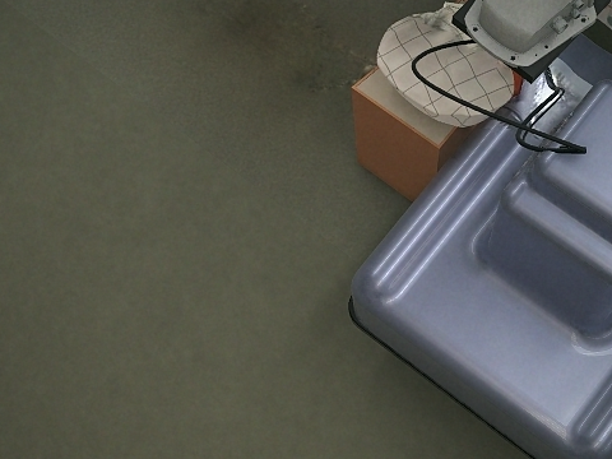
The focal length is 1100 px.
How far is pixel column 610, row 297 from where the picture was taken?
About 1.80 meters.
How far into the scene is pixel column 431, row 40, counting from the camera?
About 2.07 meters.
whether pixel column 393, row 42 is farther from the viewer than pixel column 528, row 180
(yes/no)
Yes.
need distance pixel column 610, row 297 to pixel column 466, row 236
About 0.35 meters.
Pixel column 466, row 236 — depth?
About 2.07 meters.
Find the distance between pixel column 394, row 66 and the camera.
About 2.08 meters.
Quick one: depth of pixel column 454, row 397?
About 2.18 meters.
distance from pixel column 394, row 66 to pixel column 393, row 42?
About 0.06 meters.
